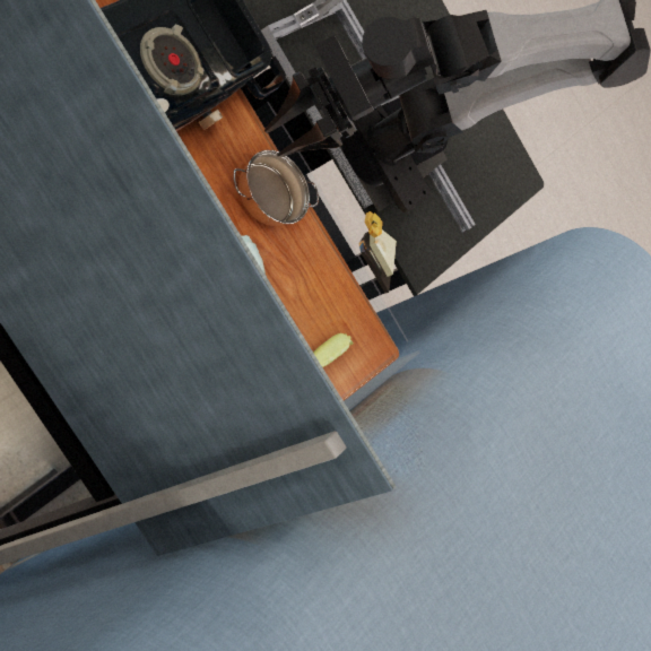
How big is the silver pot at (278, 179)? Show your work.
Physical size ≈ 9.7 cm
Opposite edges: (249, 161), (300, 219)
Size in pixels = √((300 - 249)² + (219 - 161)²) = 77 px
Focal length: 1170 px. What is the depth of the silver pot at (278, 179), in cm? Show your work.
Depth = focal length × physical size / size in pixels = 1170 × 9.7 / 77 = 147.4 cm
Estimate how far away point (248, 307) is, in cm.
107.9
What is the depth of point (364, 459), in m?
1.093
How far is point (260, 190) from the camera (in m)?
1.495
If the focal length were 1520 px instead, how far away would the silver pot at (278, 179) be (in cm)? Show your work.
Depth = focal length × physical size / size in pixels = 1520 × 9.7 / 77 = 191.5 cm
